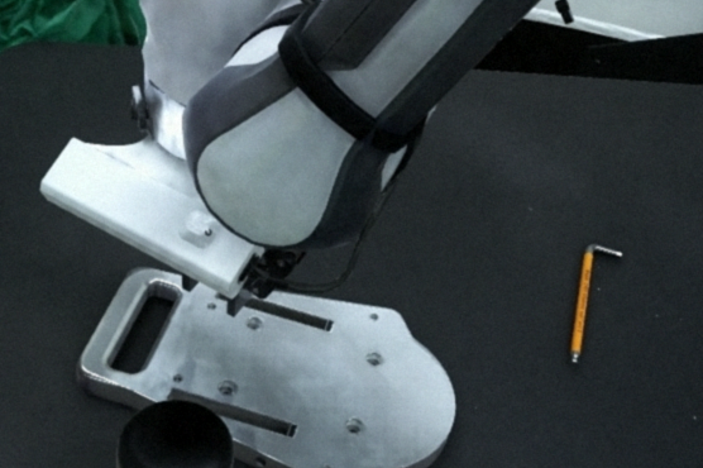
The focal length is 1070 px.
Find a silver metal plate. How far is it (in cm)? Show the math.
Position in the image: (287, 404)
Edge pixels: (116, 294), (444, 444)
Size in the image = √((444 - 116)² + (444 - 294)²) = 361 px
Actual size ≈ 28.4 cm
Distance = focal length × actual size / size in the image = 1070 × 28.4 / 361 = 84.2 cm
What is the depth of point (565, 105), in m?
1.175
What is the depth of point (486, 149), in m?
1.097
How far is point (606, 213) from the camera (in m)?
1.056
